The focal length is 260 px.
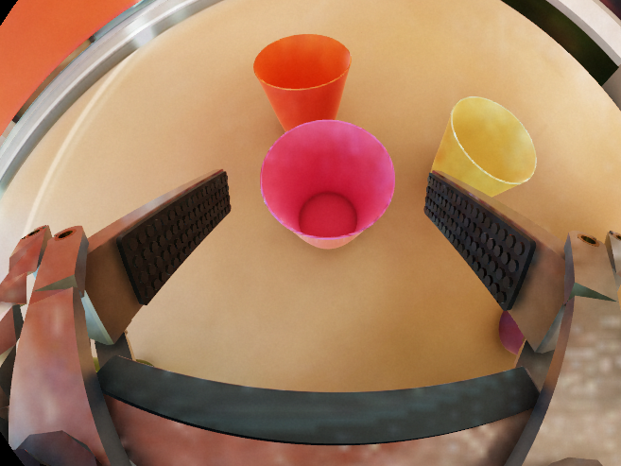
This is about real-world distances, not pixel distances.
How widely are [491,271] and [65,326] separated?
87mm

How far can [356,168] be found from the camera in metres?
0.185

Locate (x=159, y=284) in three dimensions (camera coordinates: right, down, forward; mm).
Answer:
(-43, 15, 65)

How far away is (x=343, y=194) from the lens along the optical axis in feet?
0.739

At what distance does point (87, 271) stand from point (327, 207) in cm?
19.7

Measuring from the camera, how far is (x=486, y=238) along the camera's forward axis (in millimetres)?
62

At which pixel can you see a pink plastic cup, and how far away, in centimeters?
(338, 189), 22.3 centimeters

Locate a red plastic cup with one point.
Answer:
(295,83)

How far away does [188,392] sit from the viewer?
19mm

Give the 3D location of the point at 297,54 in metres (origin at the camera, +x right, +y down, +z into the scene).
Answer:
(-0.014, -0.163, 0.202)

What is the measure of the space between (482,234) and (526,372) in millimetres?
56

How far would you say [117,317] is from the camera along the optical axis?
0.163 feet

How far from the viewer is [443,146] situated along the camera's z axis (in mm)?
172

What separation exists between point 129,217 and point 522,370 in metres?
0.085

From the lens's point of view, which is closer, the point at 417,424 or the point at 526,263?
the point at 417,424

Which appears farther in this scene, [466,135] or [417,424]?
[466,135]

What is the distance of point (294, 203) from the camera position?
21.1cm

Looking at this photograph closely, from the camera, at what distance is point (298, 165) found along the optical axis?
0.608 feet

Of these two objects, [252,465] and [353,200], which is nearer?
[252,465]
